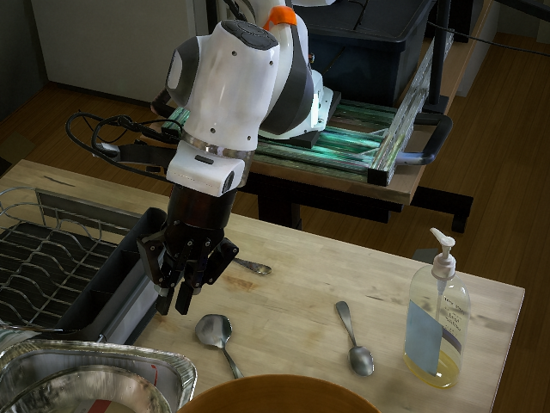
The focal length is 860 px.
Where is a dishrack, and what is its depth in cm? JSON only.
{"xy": [95, 219], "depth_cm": 152.2}
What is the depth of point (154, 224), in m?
1.456
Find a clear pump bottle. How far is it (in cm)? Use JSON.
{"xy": [448, 305], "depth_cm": 120.6}
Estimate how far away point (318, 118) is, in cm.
180.8
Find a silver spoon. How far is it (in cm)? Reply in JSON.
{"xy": [207, 329], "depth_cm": 140.2}
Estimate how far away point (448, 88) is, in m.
2.001
